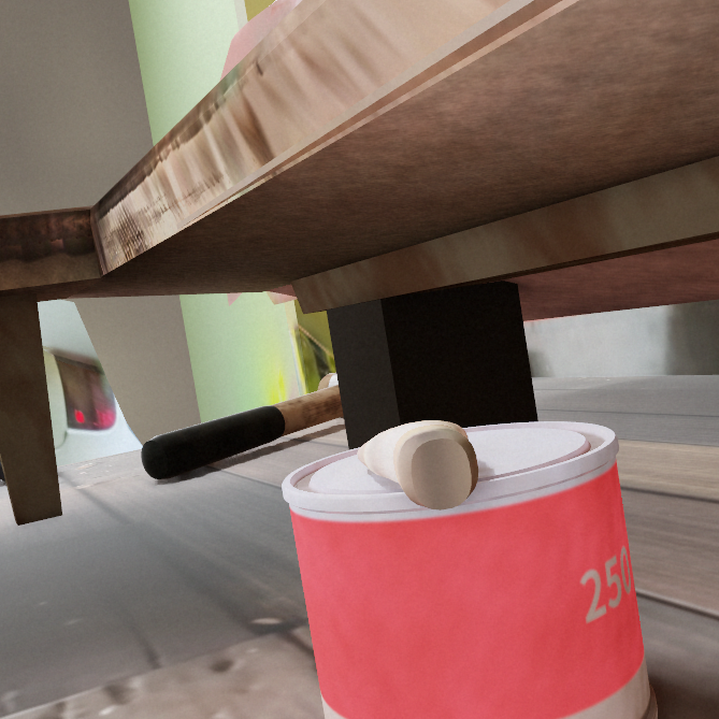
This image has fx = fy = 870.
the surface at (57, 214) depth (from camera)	52.5 cm
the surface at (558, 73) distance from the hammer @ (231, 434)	53.9 cm
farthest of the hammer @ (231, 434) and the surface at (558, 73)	the hammer @ (231, 434)
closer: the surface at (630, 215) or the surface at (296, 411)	the surface at (630, 215)
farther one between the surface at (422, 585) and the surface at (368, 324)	the surface at (368, 324)
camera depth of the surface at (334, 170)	27.5 cm
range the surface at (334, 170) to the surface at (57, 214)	30.6 cm
